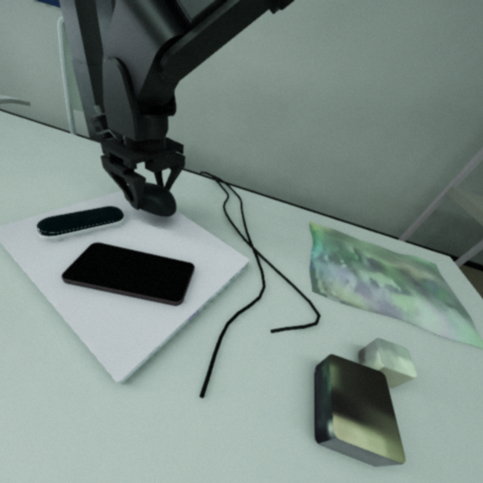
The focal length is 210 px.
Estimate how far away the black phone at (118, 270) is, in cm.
28.6
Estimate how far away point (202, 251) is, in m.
0.37
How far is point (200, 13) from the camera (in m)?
0.21
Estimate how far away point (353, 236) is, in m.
0.55
